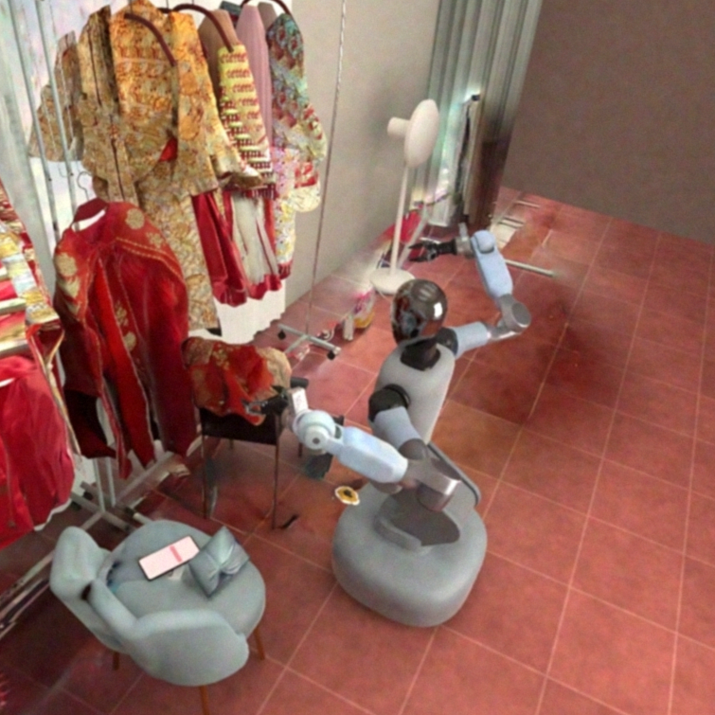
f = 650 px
Depth-wise, the black chair near column 211, row 428 or the smartphone near column 168, row 558: which comes first? Answer in JSON.
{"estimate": "smartphone"}
how about point column 103, row 226, is it farther than 2.8 meters from the camera
Answer in JSON.
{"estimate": false}
Depth of the red garment near column 99, row 289 from the viewer, in m? Answer in JSON.
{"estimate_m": 1.90}
How far would I have to move to get from the black chair near column 211, row 428 to the light blue cushion near column 220, row 558 in a straight line, in m? Answer in JSON.
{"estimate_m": 0.67}
